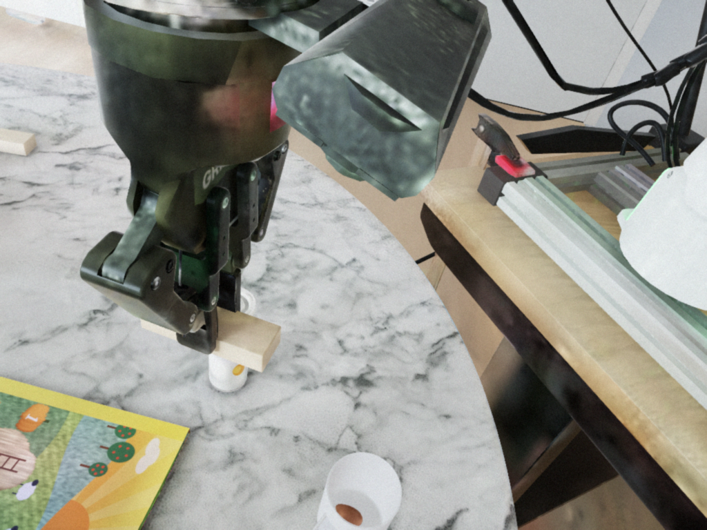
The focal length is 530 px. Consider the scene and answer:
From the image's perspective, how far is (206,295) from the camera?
0.810ft

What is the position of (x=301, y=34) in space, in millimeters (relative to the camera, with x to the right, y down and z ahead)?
(-16, -70, 161)

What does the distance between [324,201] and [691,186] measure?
37.5 cm

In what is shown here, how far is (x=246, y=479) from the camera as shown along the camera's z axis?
0.355 metres

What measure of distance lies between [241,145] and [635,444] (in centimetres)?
50.7

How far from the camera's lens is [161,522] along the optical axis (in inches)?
12.85

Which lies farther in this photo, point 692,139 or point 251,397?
point 692,139

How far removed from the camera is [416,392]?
0.433 m

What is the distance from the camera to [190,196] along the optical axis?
0.205 metres

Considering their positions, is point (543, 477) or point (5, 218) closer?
point (5, 218)

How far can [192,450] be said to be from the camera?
36.3 cm

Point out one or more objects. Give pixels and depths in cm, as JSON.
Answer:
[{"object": "wooden block", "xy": [258, 339], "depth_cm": 28.7}]

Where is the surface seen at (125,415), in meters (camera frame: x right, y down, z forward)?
(-0.158, 0.104, 0.364)

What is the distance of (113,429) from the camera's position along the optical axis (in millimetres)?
355

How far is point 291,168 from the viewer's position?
645 mm

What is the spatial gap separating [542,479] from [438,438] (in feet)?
2.771

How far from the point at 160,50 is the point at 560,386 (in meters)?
0.557

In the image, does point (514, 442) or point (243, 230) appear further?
point (514, 442)
